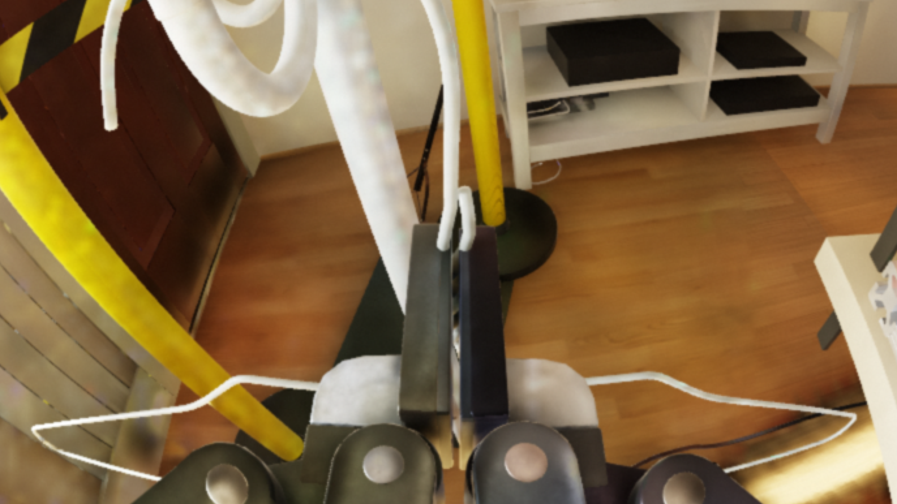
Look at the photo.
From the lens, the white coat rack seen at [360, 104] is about 28.9cm away.
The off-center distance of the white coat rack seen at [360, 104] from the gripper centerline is 5.8cm to the left.
